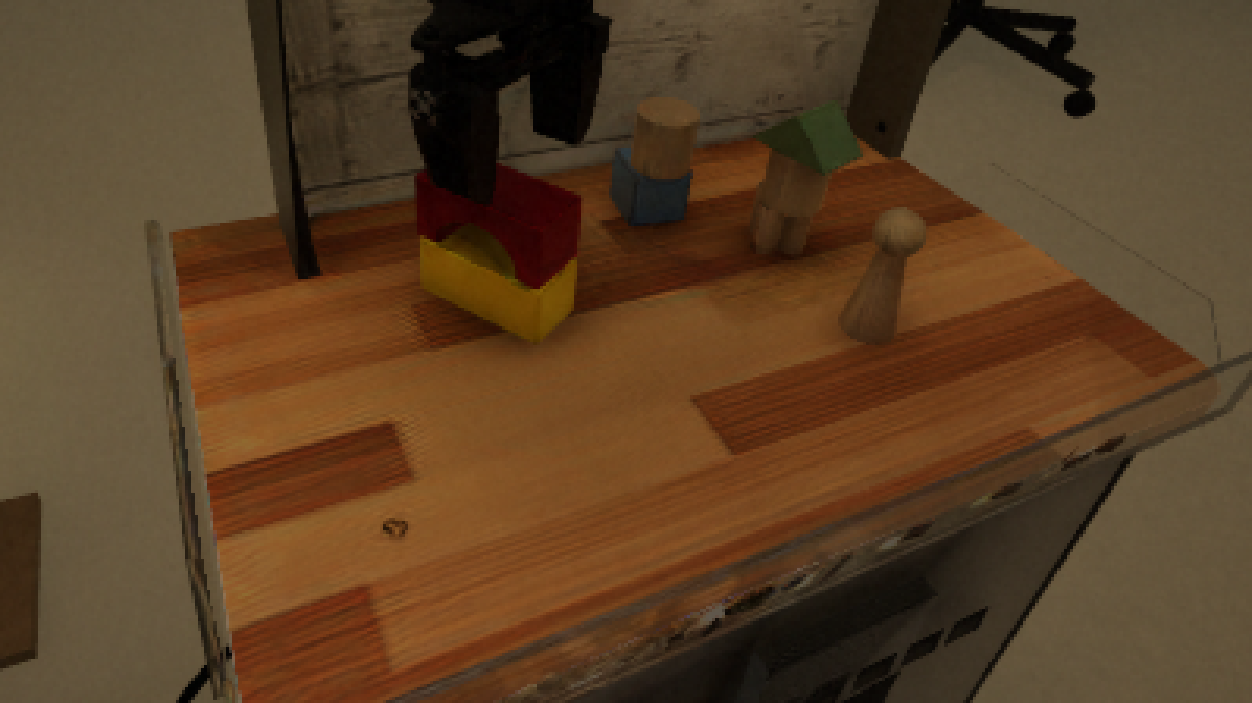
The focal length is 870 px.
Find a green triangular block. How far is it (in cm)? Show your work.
Position in the image: (820, 145)
Opposite edges: (795, 116), (822, 175)
Size in pixels = sqrt((822 - 795)^2 + (175 - 116)^2) = 65 px
Real size: about 2.7 cm
Depth = focal length * real size / size in pixels = 870 * 2.7 / 65 = 36.1 cm
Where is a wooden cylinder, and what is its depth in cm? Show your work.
Position in the image: (669, 139)
Opposite edges: (659, 178), (669, 97)
Size in pixels = sqrt((669 - 659)^2 + (178 - 97)^2) = 82 px
Real size: about 3.8 cm
Depth = focal length * real size / size in pixels = 870 * 3.8 / 82 = 40.3 cm
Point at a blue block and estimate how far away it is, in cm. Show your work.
Position in the image: (626, 186)
Opposite edges: (612, 183), (690, 196)
Size in pixels = sqrt((690 - 612)^2 + (196 - 183)^2) = 79 px
Real size: about 3.9 cm
Depth = focal length * real size / size in pixels = 870 * 3.9 / 79 = 42.9 cm
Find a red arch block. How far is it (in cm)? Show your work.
Position in the image: (553, 230)
Opposite edges: (414, 184), (576, 249)
Size in pixels = sqrt((576 - 414)^2 + (249 - 184)^2) = 175 px
Real size: about 6.9 cm
Depth = focal length * real size / size in pixels = 870 * 6.9 / 175 = 34.3 cm
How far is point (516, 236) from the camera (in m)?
0.325
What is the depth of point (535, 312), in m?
0.339
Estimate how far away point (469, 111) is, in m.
0.276
